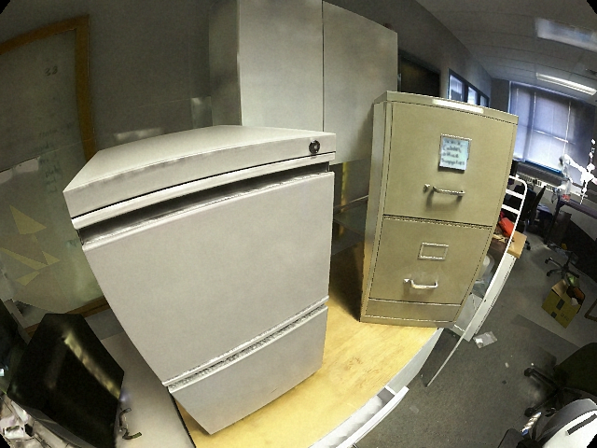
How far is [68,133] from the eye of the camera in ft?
1.992

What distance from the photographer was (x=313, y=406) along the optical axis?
0.581 m

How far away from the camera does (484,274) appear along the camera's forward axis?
41.26 inches

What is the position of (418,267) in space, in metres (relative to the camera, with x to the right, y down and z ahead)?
(0.373, 0.135, 0.713)

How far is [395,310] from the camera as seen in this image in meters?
0.807

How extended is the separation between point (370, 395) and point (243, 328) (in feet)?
1.613

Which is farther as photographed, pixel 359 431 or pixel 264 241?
pixel 359 431

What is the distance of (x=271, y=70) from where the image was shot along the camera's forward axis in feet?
2.519

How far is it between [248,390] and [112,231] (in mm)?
451

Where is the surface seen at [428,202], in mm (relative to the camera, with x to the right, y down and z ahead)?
(353, -59, 617)

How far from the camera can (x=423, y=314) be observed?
786mm

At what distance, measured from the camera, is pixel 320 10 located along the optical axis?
76.5 centimetres

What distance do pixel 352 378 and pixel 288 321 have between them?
1.276ft

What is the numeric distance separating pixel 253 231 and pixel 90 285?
103.5 cm

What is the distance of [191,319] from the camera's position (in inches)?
12.68

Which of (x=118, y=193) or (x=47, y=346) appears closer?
(x=118, y=193)

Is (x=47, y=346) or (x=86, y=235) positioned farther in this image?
(x=47, y=346)

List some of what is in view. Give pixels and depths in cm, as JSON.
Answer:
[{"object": "note", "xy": [457, 158], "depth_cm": 54.2}, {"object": "chair", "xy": [534, 371], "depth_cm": 107.6}]
